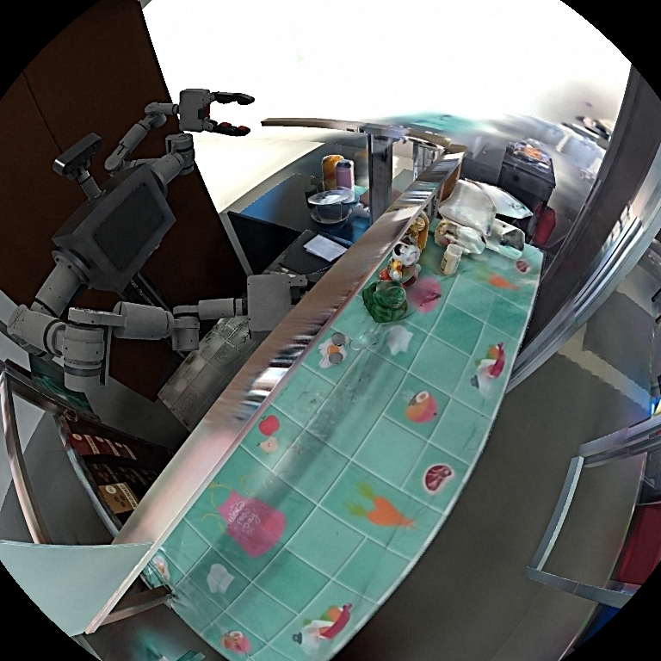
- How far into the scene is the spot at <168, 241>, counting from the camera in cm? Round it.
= 130
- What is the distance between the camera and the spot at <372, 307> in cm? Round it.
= 56
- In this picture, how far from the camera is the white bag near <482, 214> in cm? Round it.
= 57
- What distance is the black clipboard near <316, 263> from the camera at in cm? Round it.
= 103
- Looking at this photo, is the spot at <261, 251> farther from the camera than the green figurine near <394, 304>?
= yes
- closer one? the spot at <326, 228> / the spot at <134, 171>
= spot at <134, 171>
